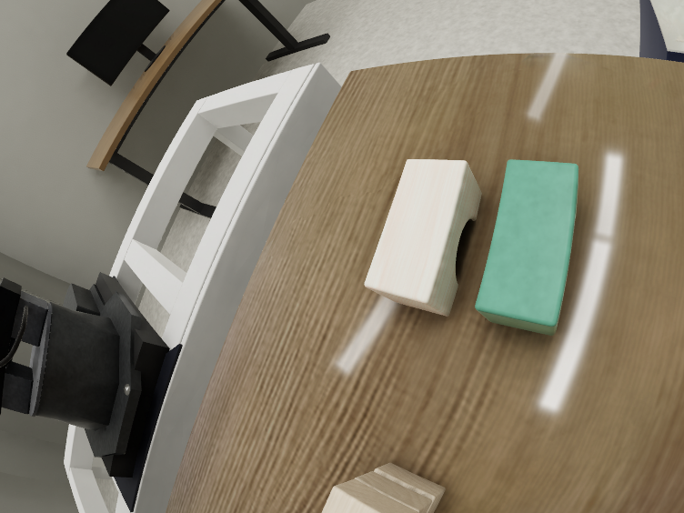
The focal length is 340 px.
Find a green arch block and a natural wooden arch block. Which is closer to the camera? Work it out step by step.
Green arch block: pixel (537, 267), depth ≈ 9.6 cm
Natural wooden arch block: pixel (396, 270), depth ≈ 12.6 cm
Depths: 9.6 < 12.6
Answer: green arch block
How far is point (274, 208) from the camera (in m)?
0.27
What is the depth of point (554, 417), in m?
0.09
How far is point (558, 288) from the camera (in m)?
0.09
